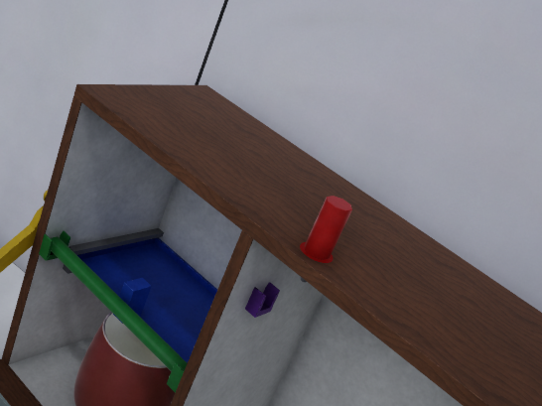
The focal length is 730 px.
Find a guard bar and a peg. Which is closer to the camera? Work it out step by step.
Guard bar: at (173, 357), depth ≈ 52.3 cm
Peg: at (330, 228), depth ≈ 43.2 cm
Depths: 43.2 < 52.3
Closer: peg
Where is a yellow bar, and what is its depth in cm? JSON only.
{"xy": [7, 258], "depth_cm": 59.2}
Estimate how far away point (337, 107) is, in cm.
62.7
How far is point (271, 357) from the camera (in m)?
0.585
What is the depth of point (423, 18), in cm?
57.6
